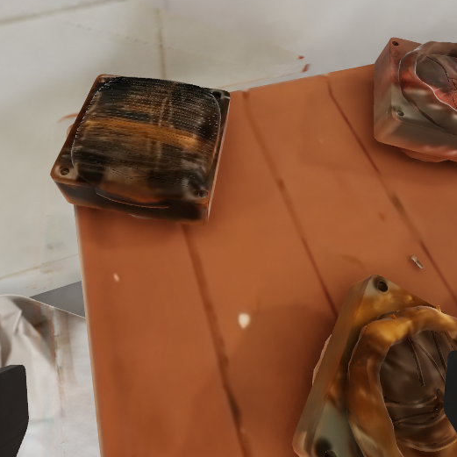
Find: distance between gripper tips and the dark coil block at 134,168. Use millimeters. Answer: about 111 mm
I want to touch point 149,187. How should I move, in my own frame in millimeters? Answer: 30 mm to the left, 35 mm up, 94 mm forward
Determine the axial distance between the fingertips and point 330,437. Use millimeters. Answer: about 42 mm
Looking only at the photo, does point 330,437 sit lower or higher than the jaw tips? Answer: lower
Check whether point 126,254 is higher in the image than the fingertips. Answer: yes
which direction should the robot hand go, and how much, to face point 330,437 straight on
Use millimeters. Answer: 38 mm to the right, 48 mm down
